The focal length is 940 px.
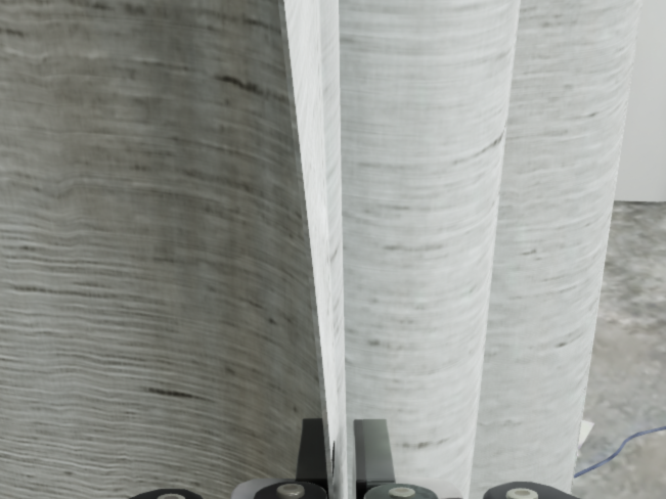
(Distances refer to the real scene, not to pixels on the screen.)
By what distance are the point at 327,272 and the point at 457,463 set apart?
0.496ft

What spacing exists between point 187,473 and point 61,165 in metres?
0.11

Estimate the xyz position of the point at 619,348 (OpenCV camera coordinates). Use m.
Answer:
(0.600, 0.207, 1.961)

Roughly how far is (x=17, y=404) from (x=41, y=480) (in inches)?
1.34

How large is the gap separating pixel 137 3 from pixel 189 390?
11.4cm

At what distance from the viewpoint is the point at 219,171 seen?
0.22 metres

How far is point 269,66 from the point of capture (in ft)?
0.66

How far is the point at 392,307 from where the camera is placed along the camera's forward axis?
0.26 metres

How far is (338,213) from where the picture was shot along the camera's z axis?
18.0 centimetres

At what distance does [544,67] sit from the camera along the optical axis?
0.33m

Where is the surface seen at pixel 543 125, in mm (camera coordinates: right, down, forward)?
(77, -46, 345)

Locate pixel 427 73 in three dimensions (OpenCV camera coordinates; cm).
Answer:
(2.1, -4.0, 21.5)

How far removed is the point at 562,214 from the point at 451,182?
152 mm

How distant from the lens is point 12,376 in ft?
0.91

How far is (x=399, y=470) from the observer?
292 millimetres

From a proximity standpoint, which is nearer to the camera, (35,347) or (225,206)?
(225,206)

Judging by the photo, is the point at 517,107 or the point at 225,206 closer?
the point at 225,206

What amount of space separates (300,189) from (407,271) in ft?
0.44

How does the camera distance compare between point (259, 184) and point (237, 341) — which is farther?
point (237, 341)

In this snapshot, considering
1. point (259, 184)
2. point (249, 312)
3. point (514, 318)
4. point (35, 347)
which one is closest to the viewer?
point (259, 184)

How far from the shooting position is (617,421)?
1800 mm

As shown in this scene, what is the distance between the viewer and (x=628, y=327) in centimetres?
201.1

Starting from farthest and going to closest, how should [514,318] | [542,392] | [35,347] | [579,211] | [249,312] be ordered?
[542,392]
[514,318]
[579,211]
[35,347]
[249,312]
